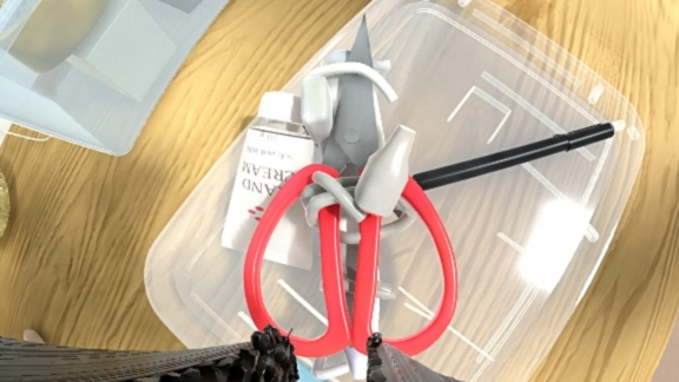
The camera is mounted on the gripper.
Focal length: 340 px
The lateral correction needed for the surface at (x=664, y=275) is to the right.
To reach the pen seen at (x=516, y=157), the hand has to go right.
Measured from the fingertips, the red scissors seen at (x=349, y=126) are 4.2 in away.
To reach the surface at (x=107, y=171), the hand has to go left.
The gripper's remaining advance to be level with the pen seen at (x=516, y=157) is 4.3 in.
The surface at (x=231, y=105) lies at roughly 8.0 in from the camera.
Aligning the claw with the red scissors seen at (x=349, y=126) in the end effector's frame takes 0.1 in to the left and 2.5 in up.
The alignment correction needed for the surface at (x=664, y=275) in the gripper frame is 8.3 in to the right and 1.3 in down.
